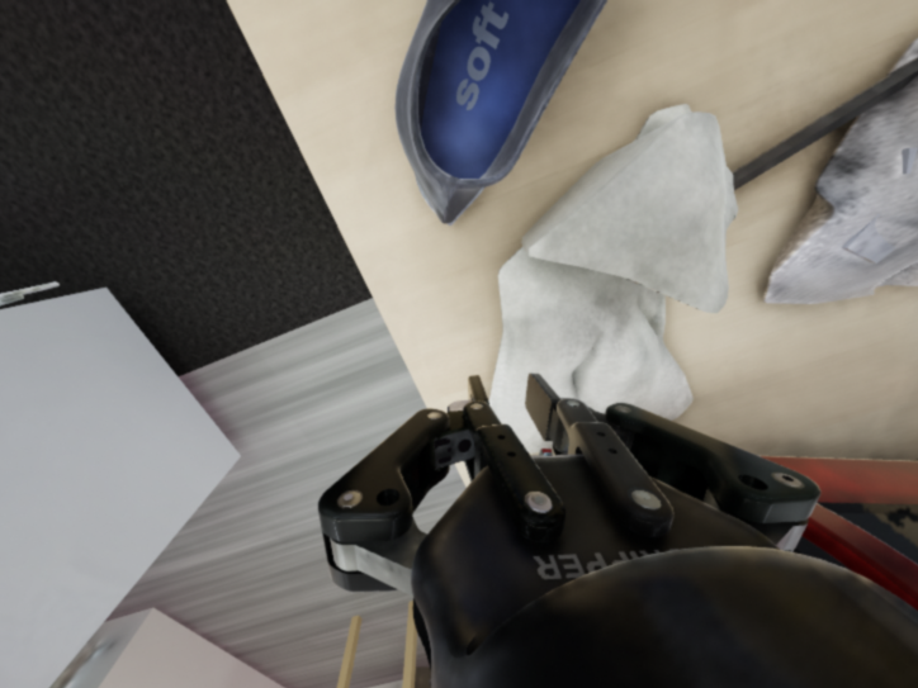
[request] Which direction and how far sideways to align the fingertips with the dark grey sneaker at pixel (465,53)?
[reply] 0.8 inches to the left
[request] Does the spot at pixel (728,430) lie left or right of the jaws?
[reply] right
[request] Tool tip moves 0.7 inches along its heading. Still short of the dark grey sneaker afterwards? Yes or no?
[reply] yes
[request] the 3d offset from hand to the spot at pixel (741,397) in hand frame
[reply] 9.5 inches to the right, 1.9 inches down, 3.1 inches forward
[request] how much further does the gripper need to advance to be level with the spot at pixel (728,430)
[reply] 3.3 inches
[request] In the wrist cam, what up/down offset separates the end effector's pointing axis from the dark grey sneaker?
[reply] 6.5 inches up
